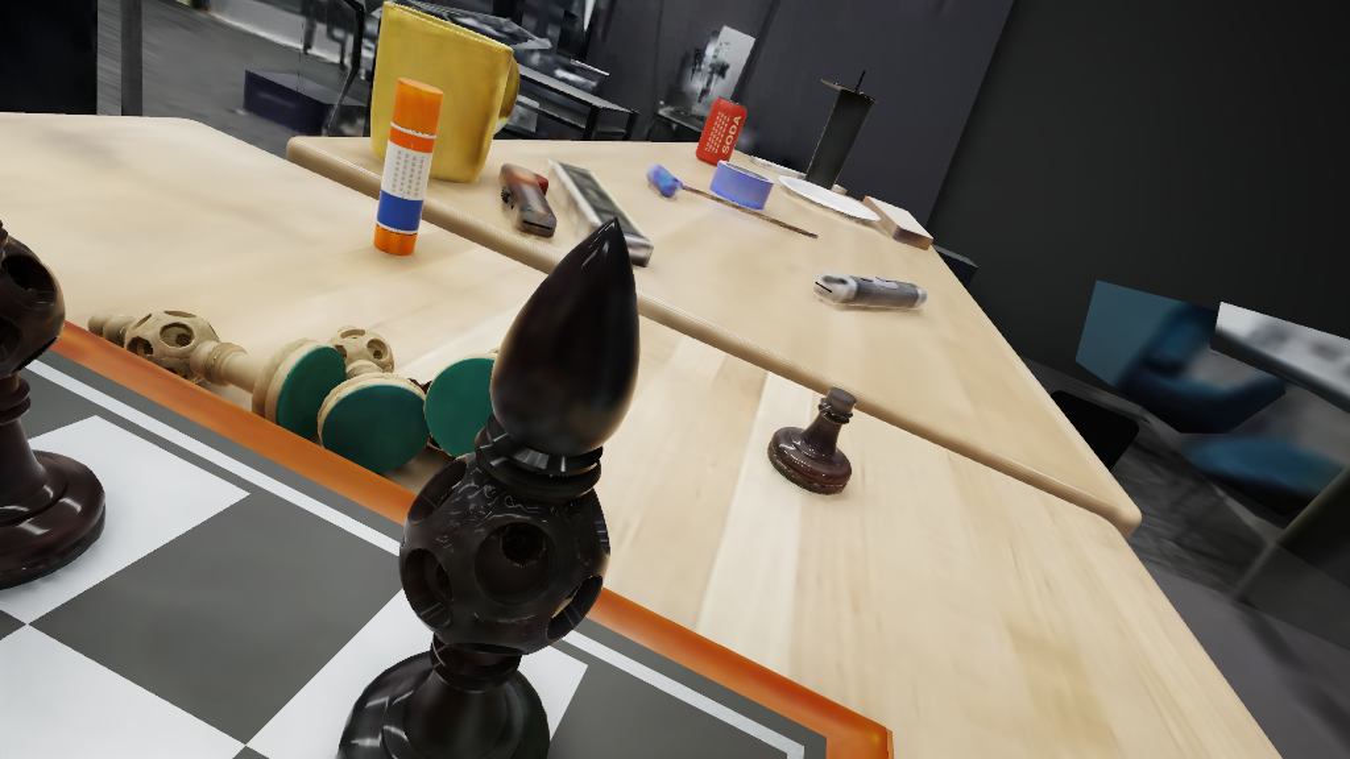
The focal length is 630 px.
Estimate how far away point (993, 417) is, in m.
0.430
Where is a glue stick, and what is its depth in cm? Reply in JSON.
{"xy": [410, 154], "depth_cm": 29.5}
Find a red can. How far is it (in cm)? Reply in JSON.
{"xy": [732, 119], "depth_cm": 114.9}
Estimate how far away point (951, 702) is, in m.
0.180
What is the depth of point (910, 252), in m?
1.104
